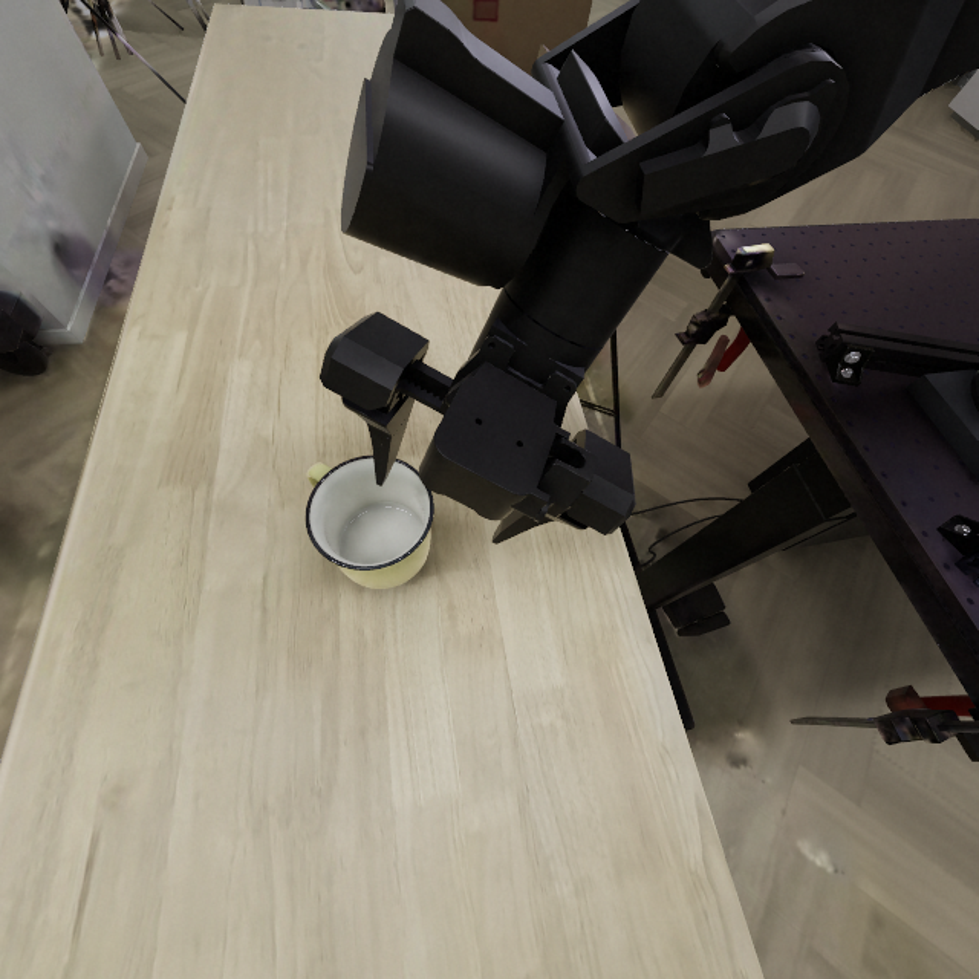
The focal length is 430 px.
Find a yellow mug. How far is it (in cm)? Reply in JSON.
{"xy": [357, 534], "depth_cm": 39.7}
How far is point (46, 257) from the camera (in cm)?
122.4
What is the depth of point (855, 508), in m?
0.425
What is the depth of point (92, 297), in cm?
137.5
